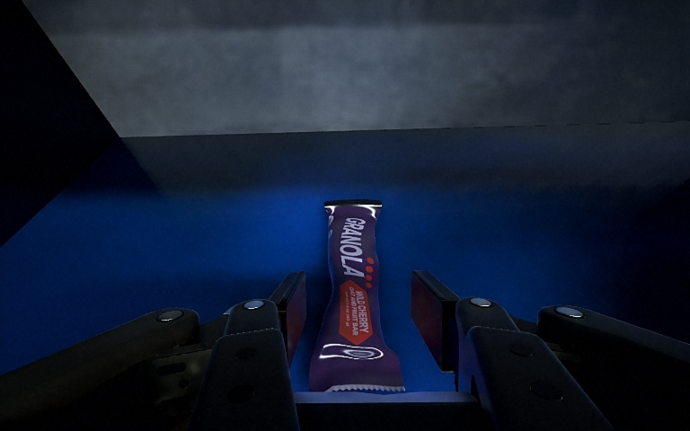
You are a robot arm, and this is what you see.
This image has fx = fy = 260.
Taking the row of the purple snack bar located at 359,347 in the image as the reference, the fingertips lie above it.
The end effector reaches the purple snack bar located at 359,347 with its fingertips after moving 0.3 cm to the right, 4.4 cm down and 3.0 cm forward.
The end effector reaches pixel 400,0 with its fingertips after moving 4.8 cm to the right, 23.6 cm up and 15.1 cm forward.
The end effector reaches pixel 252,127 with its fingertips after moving 12.8 cm to the left, 13.8 cm up and 23.6 cm forward.
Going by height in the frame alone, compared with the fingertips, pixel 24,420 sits lower.
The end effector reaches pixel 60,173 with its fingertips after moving 30.7 cm to the left, 6.9 cm up and 16.3 cm forward.
